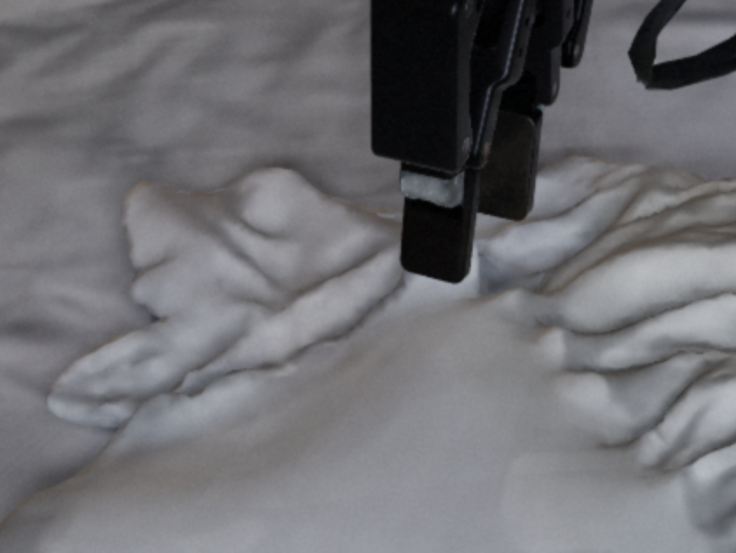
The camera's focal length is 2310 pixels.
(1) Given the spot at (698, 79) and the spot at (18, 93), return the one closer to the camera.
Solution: That's the spot at (698, 79).
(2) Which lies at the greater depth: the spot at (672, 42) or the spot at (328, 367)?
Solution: Looks like the spot at (672, 42).
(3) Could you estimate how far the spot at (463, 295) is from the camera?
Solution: Approximately 35.8 inches.
